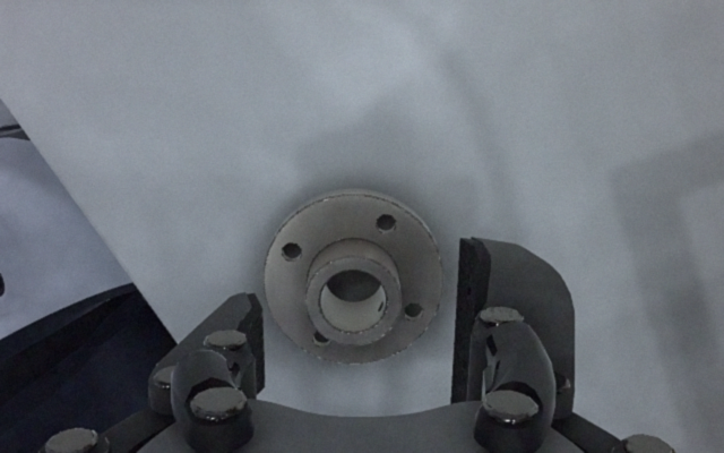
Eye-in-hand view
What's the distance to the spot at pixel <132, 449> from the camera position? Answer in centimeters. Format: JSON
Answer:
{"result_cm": 12.3}
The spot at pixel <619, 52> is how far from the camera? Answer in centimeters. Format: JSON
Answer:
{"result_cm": 20.2}
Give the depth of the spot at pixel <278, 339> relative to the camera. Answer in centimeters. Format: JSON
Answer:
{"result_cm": 22.6}
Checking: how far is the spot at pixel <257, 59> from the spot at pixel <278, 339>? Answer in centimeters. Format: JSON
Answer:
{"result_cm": 8.8}
